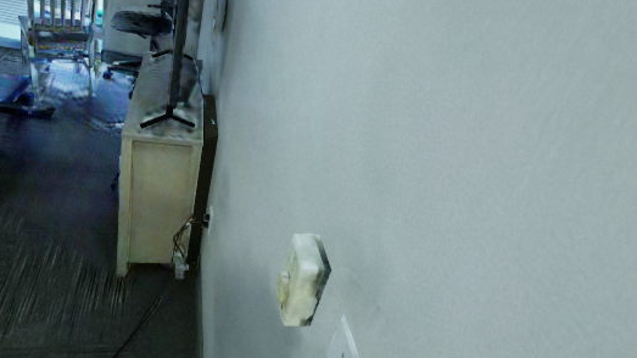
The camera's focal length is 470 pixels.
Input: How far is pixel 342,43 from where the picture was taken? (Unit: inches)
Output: 25.6
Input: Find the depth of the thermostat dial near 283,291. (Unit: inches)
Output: 25.5
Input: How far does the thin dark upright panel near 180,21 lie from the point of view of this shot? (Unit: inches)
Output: 66.8
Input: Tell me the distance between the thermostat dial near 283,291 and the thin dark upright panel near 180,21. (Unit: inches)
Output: 53.6
